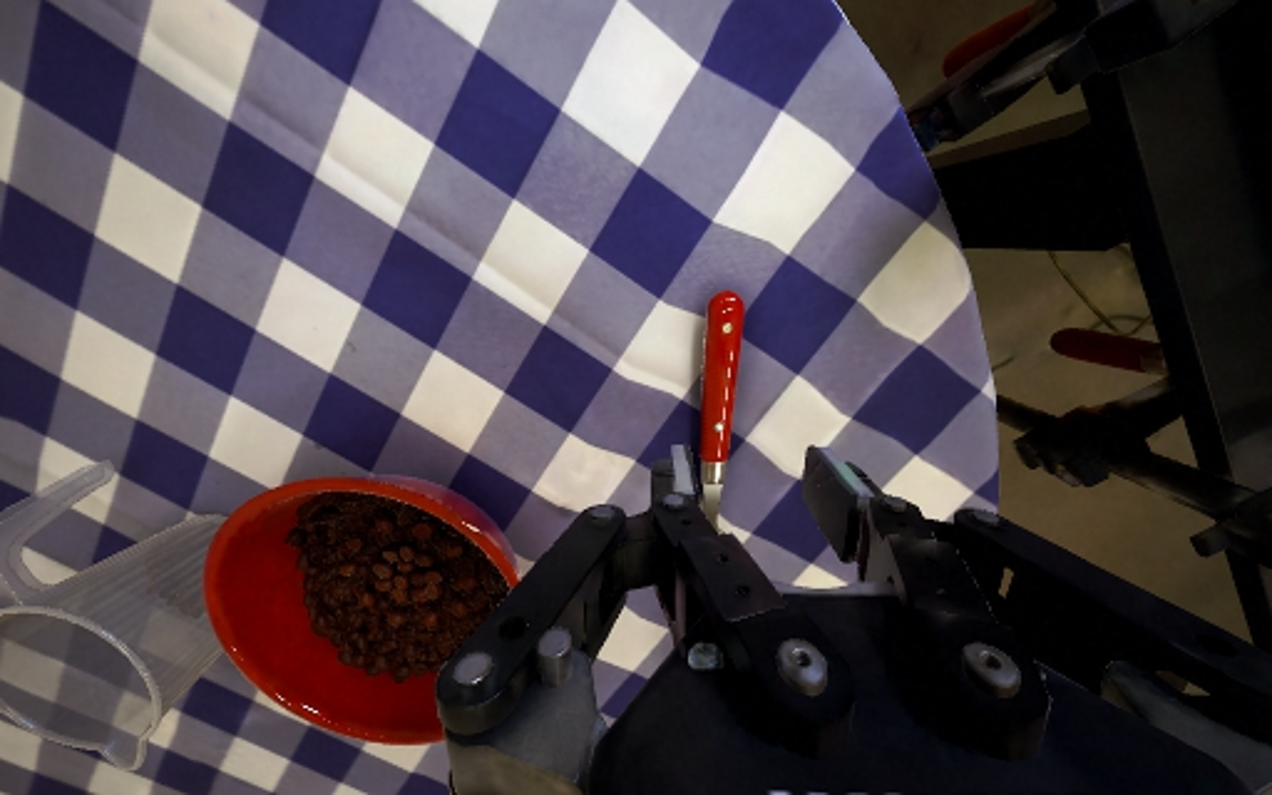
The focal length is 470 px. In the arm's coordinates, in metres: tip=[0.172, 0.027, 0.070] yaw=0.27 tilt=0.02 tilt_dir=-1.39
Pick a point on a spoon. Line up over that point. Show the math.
Spoon: at (724, 309)
Spot straight below the gripper: (718, 403)
Gap right in the picture ~ 0.000 m
Gap up in the picture ~ 0.047 m
Picture right, in the arm's axes = (cos(yaw), sin(yaw)) = (cos(0.27), sin(0.27)) = (0.964, 0.267)
Picture up, in the arm's axes = (-sin(yaw), cos(yaw)) = (-0.267, 0.964)
Move = gap right * picture right + gap up * picture up = 0.000 * (0.964, 0.267) + 0.047 * (-0.267, 0.964) = (-0.013, 0.045) m
Goal = tip + move = (0.172, 0.027) + (-0.013, 0.045) = (0.159, 0.072) m
Distance to move = sqrt((-0.013)**2 + 0.045**2) = 0.047 m
Lined up to begin with (within 0.02 m)? 0.047 >= 0.02, so no
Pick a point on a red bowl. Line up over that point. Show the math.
Red bowl: at (264, 609)
Spot straight below the gripper: (718, 403)
Gap right in the picture ~ -0.240 m
Gap up in the picture ~ -0.108 m
Picture right, in the arm's axes = (cos(yaw), sin(yaw)) = (cos(0.27), sin(0.27)) = (0.964, 0.267)
Picture up, in the arm's axes = (-sin(yaw), cos(yaw)) = (-0.267, 0.964)
Move = gap right * picture right + gap up * picture up = -0.240 * (0.964, 0.267) + (-0.108) * (-0.267, 0.964) = (-0.203, -0.168) m
Goal = tip + move = (0.172, 0.027) + (-0.203, -0.168) = (-0.031, -0.141) m
Distance to move = sqrt((-0.203)**2 + (-0.168)**2) = 0.264 m
Lined up to begin with (within 0.02 m)? 0.264 >= 0.02, so no
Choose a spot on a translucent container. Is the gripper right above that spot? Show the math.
Translucent container: at (90, 689)
Spot straight below the gripper: (718, 403)
Gap right in the picture ~ -0.315 m
Gap up in the picture ~ -0.134 m
Picture right, in the arm's axes = (cos(yaw), sin(yaw)) = (cos(0.27), sin(0.27)) = (0.964, 0.267)
Picture up, in the arm's axes = (-sin(yaw), cos(yaw)) = (-0.267, 0.964)
Move = gap right * picture right + gap up * picture up = -0.315 * (0.964, 0.267) + (-0.134) * (-0.267, 0.964) = (-0.268, -0.213) m
Goal = tip + move = (0.172, 0.027) + (-0.268, -0.213) = (-0.096, -0.186) m
Distance to move = sqrt((-0.268)**2 + (-0.213)**2) = 0.342 m
Lined up (within 0.02 m)? 0.342 >= 0.02, so no
